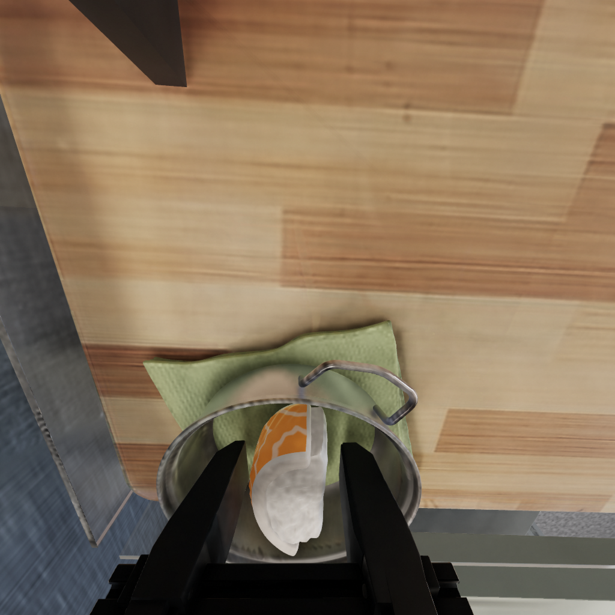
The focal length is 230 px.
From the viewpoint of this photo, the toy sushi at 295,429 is 8.4 cm away.
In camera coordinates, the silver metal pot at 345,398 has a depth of 8.1 cm.
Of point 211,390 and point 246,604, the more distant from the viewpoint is point 211,390.
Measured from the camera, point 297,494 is 8.5 cm away.
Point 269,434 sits 8.9 cm from the camera.
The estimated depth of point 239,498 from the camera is 9.4 cm.
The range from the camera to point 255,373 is 9.1 cm.
